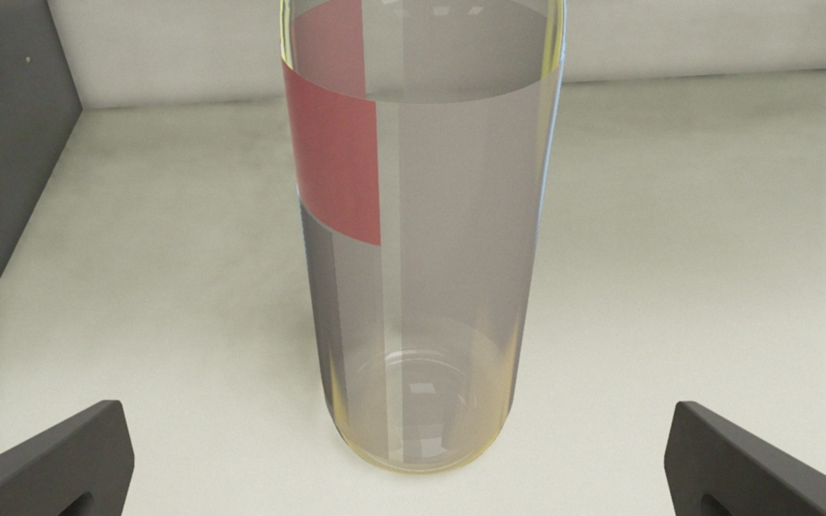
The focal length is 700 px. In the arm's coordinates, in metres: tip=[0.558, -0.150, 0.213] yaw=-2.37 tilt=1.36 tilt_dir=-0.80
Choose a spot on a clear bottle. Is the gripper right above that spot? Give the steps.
Clear bottle: pixel (462, 92)
Where the gripper would land: below the picture
Error right in the picture ≈ 0.010 m
Error up in the picture ≈ 0.036 m
Picture right, in the arm's axes = (cos(yaw), sin(yaw)) = (cos(-2.37), sin(-2.37)) = (-0.717, -0.697)
Picture up, in the arm's axes = (-sin(yaw), cos(yaw)) = (0.697, -0.717)
Move = error right × picture right + error up × picture up = 0.010 × (-0.717, -0.697) + 0.036 × (0.697, -0.717) = (0.018, -0.033) m
Goal = tip + move = (0.558, -0.150) + (0.018, -0.033) = (0.576, -0.183) m
Length of the move = √(0.018² + (-0.033)²) = 0.038 m
Lined up (within 0.02 m)? 0.038 ≥ 0.02, so no
